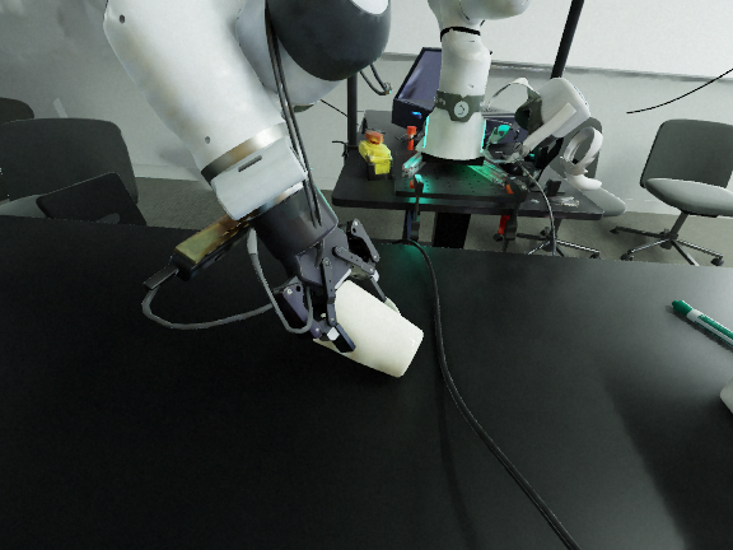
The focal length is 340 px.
From the lens, the vr controller at pixel x=577, y=171 is about 75 cm away.
The z-distance from the camera to the emergency stop button at pixel x=374, y=154 is 84 cm.
From where the picture was taken, the black cable at pixel x=476, y=427 is about 32 cm away.
Between the vr headset at pixel x=544, y=111 and the white cup at pixel x=397, y=339, the lens is nearest to the white cup.
Seen from the camera, the surface at x=429, y=316 lies at a depth of 51 cm.
As the crow flies, the surface at x=131, y=215 to the vr controller at pixel x=577, y=171 is 167 cm.
In this image, the depth of the surface at x=378, y=343 is roughly 37 cm.
